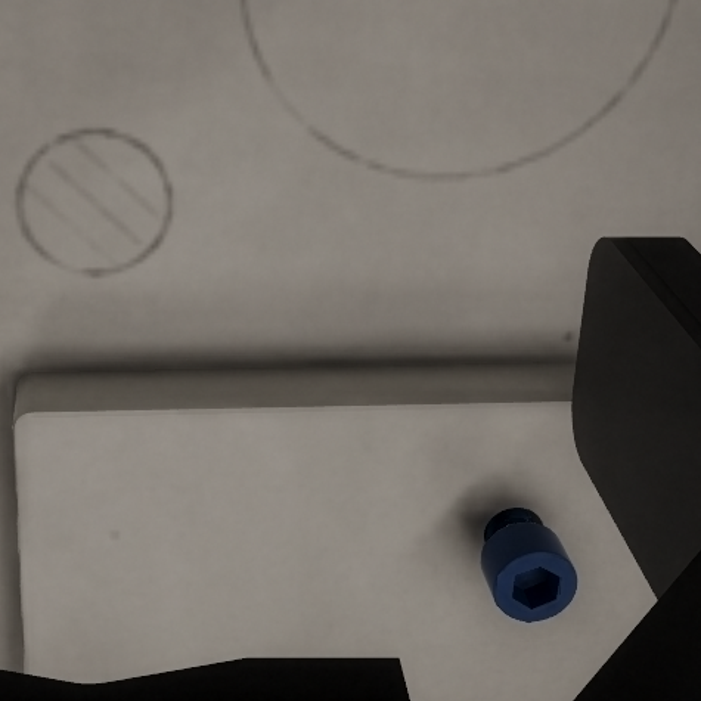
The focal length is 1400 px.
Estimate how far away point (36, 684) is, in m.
0.069
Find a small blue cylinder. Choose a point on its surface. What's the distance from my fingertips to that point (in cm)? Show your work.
Where the fingertips would meet: at (119, 306), depth ≈ 13.5 cm
Small blue cylinder: at (540, 591), depth ≈ 20.6 cm
Ahead = object depth − fingertip depth = 20.6 − 13.5 = 7.1 cm
Right of the fingertips ≈ 6.0 cm
Down from the fingertips ≈ 4.5 cm
Distance = √(ahead² + right² + down²) = √(7.1² + 6.0² + 4.5²) = 10.3 cm
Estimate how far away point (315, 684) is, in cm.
6.9
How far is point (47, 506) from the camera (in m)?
0.210
